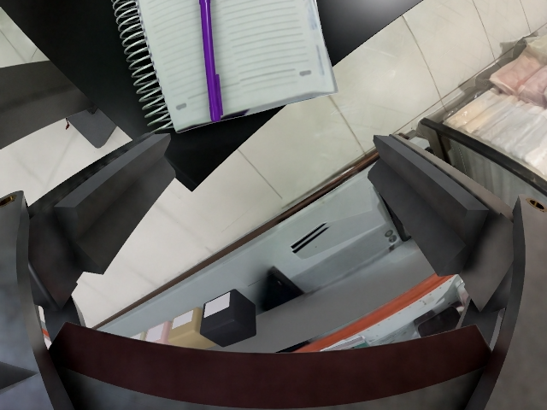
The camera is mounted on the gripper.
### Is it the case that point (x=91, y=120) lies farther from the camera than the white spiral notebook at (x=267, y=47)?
Yes.

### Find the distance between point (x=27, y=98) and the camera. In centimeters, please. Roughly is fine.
About 38 cm.

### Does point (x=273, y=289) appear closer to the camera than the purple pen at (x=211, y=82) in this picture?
No.

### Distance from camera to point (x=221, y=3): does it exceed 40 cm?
No.

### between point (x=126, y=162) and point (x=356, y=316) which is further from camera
Point (x=356, y=316).

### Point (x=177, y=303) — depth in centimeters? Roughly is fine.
About 129 cm.

